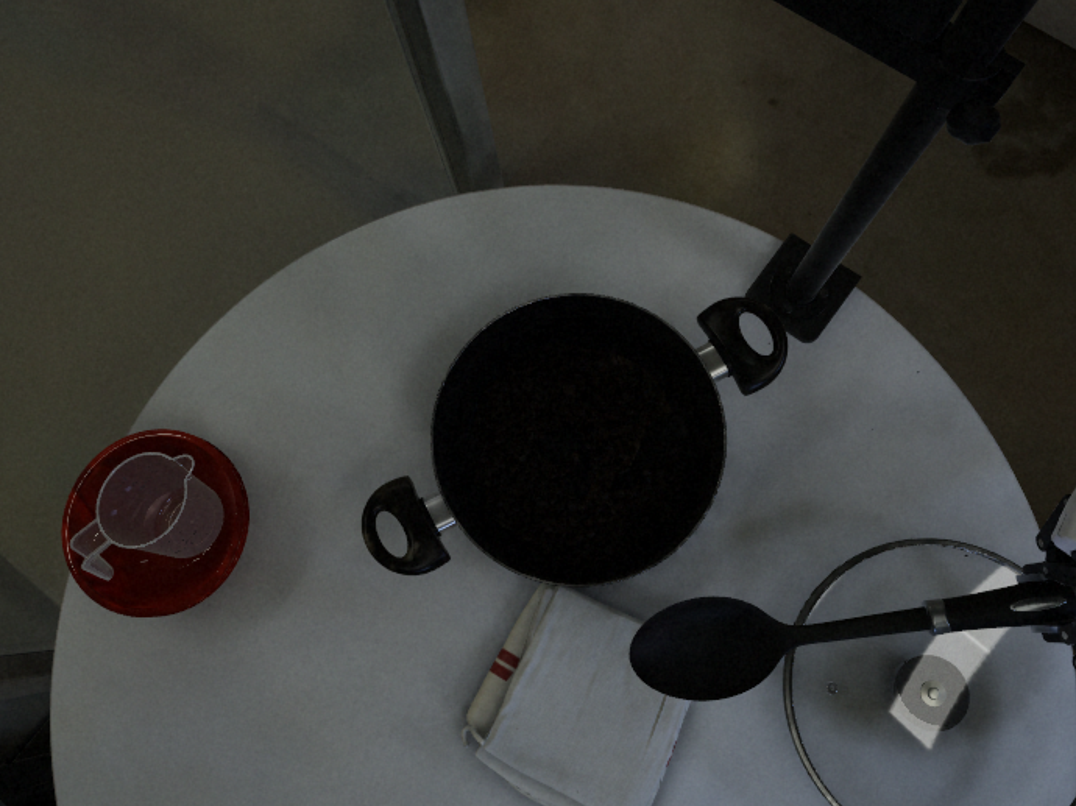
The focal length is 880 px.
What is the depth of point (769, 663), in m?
0.641
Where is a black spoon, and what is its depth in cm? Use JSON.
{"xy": [702, 635], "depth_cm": 66.4}
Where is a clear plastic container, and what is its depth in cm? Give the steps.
Pixel: (148, 498)
Endpoints: (127, 459), (153, 553)
Span in the image = sqrt((153 - 127)^2 + (553 - 459)^2) = 98 px
True span ≈ 8.5 cm
Depth = focal length * true span / span in the image = 880 * 8.5 / 98 = 76.3 cm
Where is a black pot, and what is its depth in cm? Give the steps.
Pixel: (457, 462)
Endpoints: (571, 587), (577, 293)
Span in the image = sqrt((577 - 571)^2 + (587 - 293)^2) = 294 px
True span ≈ 25.8 cm
Depth = focal length * true span / span in the image = 880 * 25.8 / 294 = 77.2 cm
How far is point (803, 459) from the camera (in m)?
0.805
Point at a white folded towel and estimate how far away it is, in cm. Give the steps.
Pixel: (543, 717)
Endpoints: (539, 804), (626, 614)
Span in the image = sqrt((626 - 539)^2 + (804 - 614)^2) = 209 px
True span ≈ 17.2 cm
Depth = focal length * true span / span in the image = 880 * 17.2 / 209 = 72.4 cm
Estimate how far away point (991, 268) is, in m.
1.570
